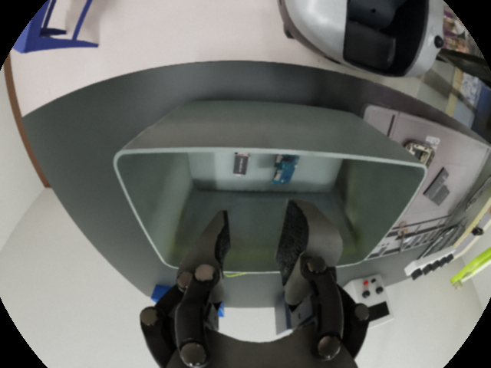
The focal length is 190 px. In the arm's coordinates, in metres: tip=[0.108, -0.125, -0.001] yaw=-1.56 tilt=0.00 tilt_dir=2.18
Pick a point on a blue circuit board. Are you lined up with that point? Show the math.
Blue circuit board: pixel (285, 164)
Where the gripper would land: (251, 158)
Offset right in the picture ≈ 0.031 m
Offset up in the picture ≈ -0.002 m
Picture right, in the arm's axes = (cos(yaw), sin(yaw)) = (cos(-1.56), sin(-1.56)) = (0.011, -1.000)
Picture up, in the arm's axes = (-sin(yaw), cos(yaw)) = (1.000, 0.011)
Move = offset right × picture right + offset up × picture up = 0.031 × (0.011, -1.000) + (-0.002) × (1.000, 0.011) = (-0.002, -0.031) m
Target = tip + move = (0.108, -0.125) + (-0.002, -0.031) = (0.106, -0.156) m
Distance to move = √((-0.002)² + (-0.031)²) = 0.031 m
Lined up (within 0.02 m)? 0.031 ≥ 0.02, so no
